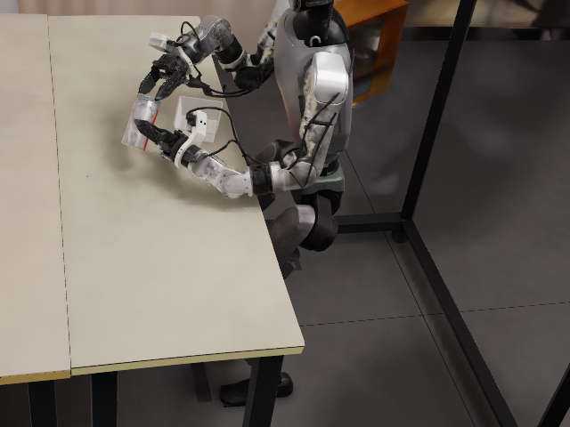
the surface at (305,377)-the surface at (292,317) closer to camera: the surface at (292,317)
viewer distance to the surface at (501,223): 10.3 ft
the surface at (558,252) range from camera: 10.0 ft
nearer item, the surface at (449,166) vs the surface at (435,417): the surface at (435,417)
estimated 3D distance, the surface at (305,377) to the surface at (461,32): 3.5 ft
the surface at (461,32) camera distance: 8.1 ft
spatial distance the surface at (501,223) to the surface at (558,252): 0.7 ft
